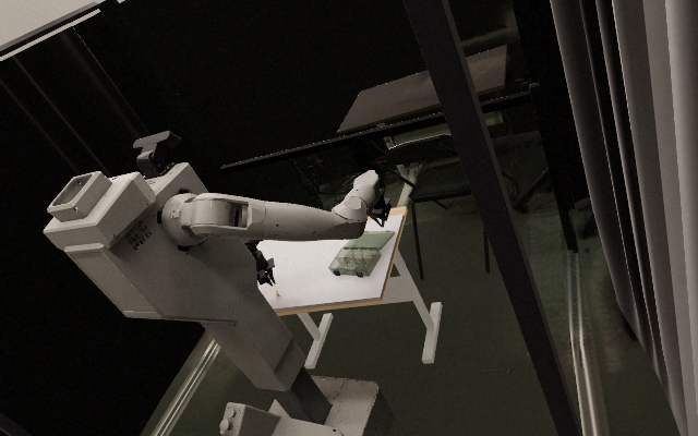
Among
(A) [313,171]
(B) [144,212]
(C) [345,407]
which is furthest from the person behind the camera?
(A) [313,171]

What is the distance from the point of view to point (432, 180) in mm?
2791

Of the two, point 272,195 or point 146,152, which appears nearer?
point 146,152

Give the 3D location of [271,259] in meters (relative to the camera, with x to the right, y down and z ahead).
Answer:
(-0.320, 0.172, 2.038)

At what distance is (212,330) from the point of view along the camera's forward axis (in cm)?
172.3

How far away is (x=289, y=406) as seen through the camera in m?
1.941

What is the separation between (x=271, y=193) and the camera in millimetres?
3640

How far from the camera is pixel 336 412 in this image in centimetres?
202.8

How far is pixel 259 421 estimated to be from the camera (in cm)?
173.1

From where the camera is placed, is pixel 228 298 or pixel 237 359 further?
pixel 237 359

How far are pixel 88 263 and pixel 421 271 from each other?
6.037ft

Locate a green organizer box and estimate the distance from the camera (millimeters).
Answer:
[353, 259], 2035 millimeters

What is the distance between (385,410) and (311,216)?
3.384 feet

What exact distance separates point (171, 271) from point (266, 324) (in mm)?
438

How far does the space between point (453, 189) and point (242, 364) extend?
142.7cm

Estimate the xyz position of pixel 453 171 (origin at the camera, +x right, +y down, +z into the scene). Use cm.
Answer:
(58.0, -25.8, 276.8)

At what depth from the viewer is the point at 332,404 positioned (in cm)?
213.6

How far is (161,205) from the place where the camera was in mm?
1423
